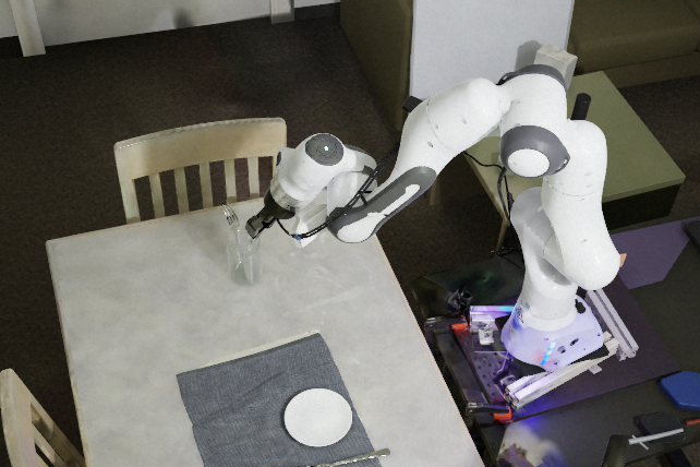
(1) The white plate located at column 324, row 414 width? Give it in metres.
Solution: For the white plate located at column 324, row 414, the width is 0.14 m.
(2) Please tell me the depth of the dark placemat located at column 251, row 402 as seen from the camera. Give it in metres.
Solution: The dark placemat located at column 251, row 402 appears at a camera distance of 2.06 m.
